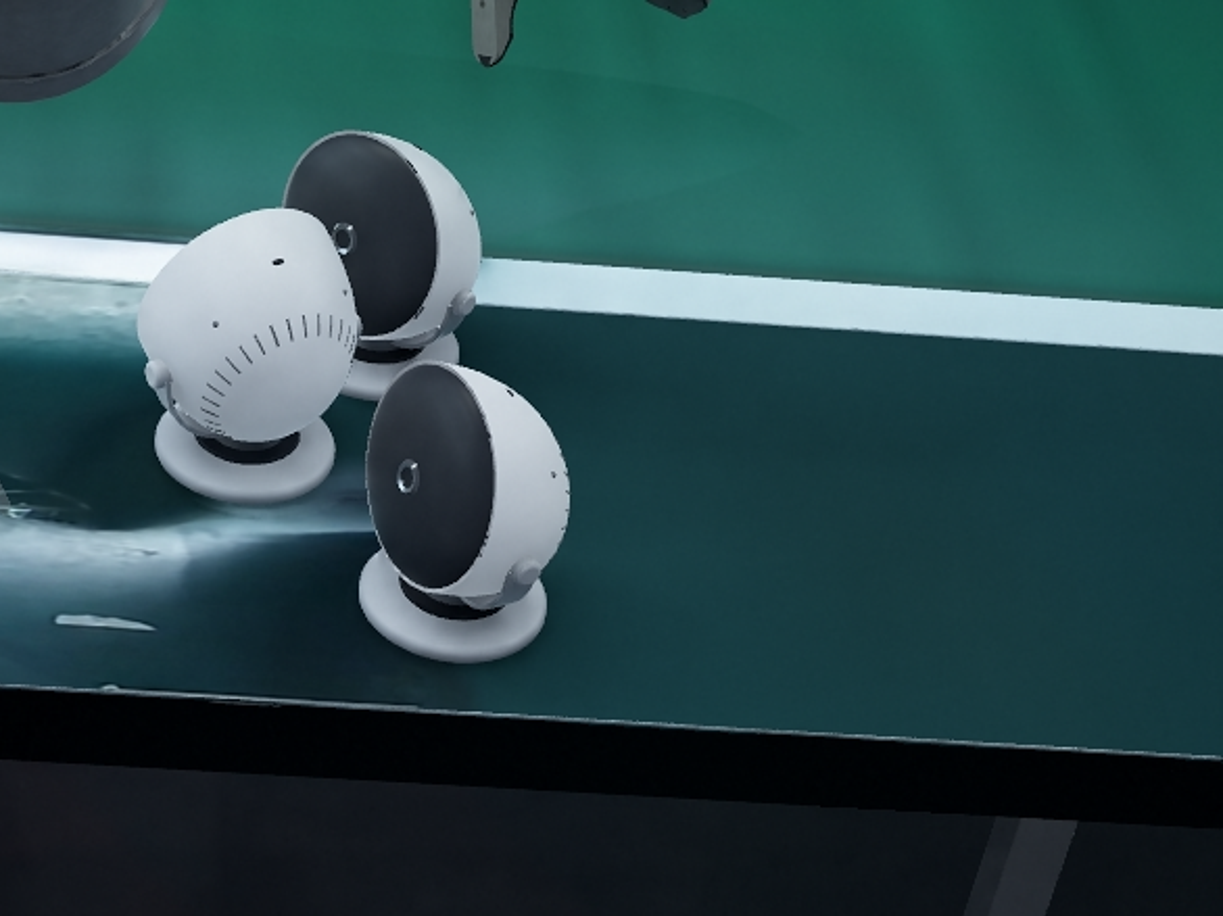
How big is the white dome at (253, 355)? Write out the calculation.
Actual span ≈ 15.4 cm
Endpoints: (233, 219), (276, 502)
Span in pixels = sqrt((276 - 233)^2 + (502 - 219)^2) = 286 px
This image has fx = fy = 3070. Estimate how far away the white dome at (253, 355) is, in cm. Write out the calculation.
Depth = focal length * actual span / span in pixels = 3070 * 15.4 / 286 = 165.3 cm
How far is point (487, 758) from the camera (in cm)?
153.1
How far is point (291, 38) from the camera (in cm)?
200.4
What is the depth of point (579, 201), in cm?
189.1
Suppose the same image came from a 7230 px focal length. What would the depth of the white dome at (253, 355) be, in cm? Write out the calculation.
Depth = focal length * actual span / span in pixels = 7230 * 15.4 / 286 = 389.3 cm
